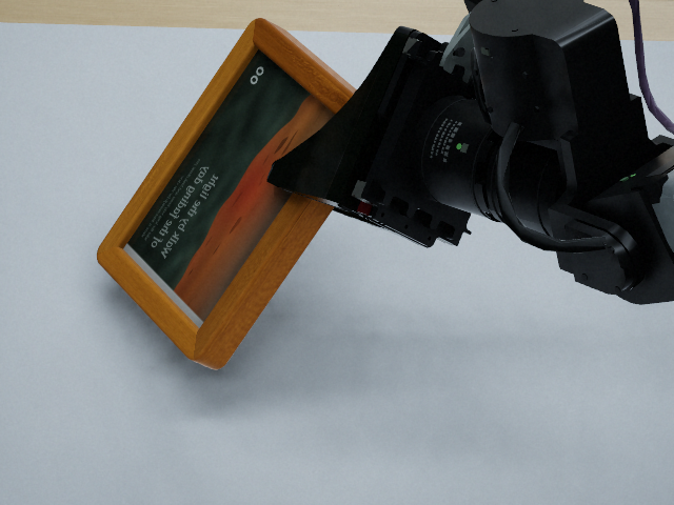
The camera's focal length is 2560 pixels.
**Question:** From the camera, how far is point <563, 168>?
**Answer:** ~1.25 m

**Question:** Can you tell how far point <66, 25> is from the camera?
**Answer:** ~1.65 m

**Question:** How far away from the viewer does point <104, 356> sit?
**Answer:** ~1.45 m

